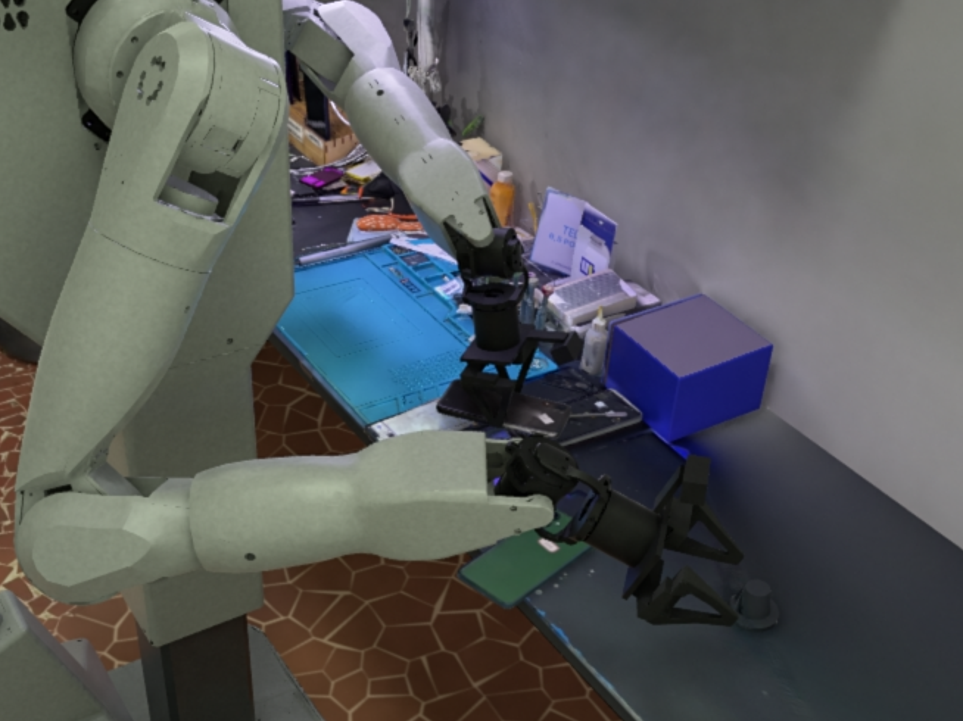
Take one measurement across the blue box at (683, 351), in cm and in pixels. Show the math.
Actual size ≈ 18.9 cm
Endpoints: (668, 303), (707, 428)
Apparent size = √((707 − 668)² + (428 − 303)²) = 131 px
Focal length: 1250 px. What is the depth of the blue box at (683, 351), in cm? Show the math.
Depth = focal length × actual size ÷ apparent size = 1250 × 18.9 ÷ 131 = 180.3 cm
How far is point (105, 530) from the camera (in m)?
1.131
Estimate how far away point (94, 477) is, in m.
1.162
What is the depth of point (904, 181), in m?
1.441
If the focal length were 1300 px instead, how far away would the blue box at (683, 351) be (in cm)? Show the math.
Depth = focal length × actual size ÷ apparent size = 1300 × 18.9 ÷ 131 = 187.6 cm
